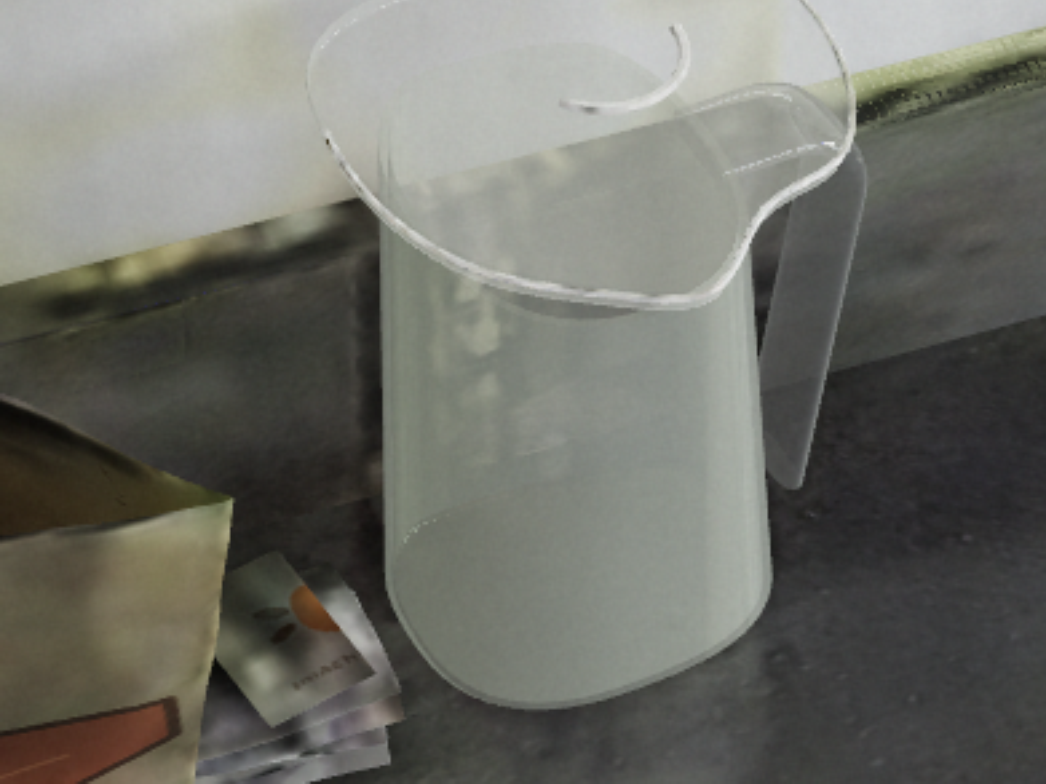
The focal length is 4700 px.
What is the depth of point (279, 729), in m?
1.228
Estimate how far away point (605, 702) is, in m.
1.277
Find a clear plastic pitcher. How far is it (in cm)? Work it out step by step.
Location: (573, 541)
Endpoints: (382, 430), (815, 423)
Apparent size = √((815 − 382)² + (430 − 423)²) = 433 px
Actual size ≈ 12.0 cm
Depth = focal length × actual size / apparent size = 4700 × 12.0 / 433 = 130.3 cm
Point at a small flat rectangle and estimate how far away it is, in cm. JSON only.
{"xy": [263, 656], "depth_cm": 123.3}
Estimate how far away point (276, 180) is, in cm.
124.9
